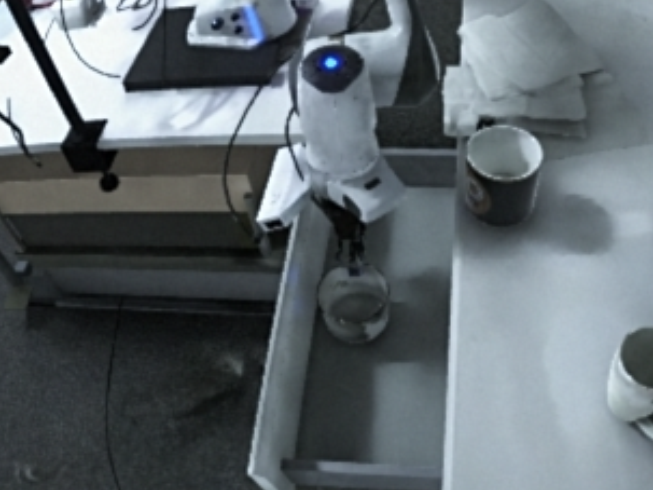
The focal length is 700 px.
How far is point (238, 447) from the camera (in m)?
1.654
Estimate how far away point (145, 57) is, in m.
1.235
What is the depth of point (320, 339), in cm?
100.2
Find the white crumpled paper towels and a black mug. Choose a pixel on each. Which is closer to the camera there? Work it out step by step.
White crumpled paper towels: pixel (531, 63), depth: about 98.5 cm
Black mug: pixel (511, 152), depth: about 84.5 cm
Compare the depths: 84.5 < 98.5
Closer to the camera: black mug
